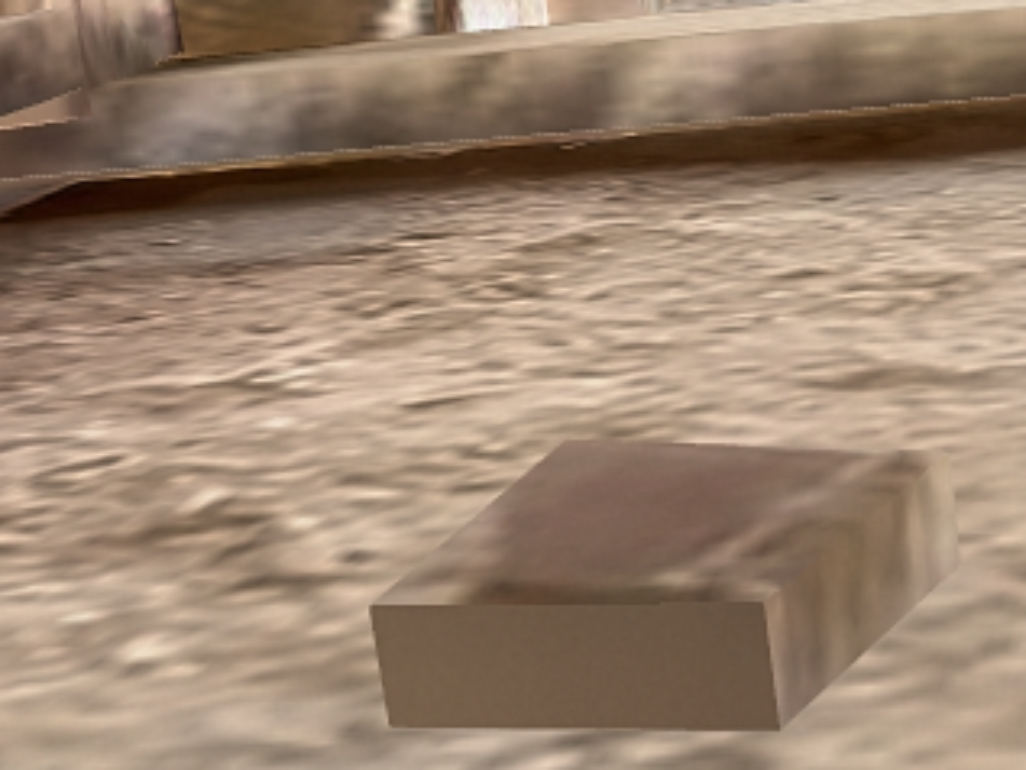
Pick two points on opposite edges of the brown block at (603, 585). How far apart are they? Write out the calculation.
Physical size: about 5.7 cm
Endpoints: (391, 585), (934, 585)
Size in pixels = 934 - 391 = 543 px
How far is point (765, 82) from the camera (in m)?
0.572
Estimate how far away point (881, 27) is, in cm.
56.2
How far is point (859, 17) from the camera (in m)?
0.571
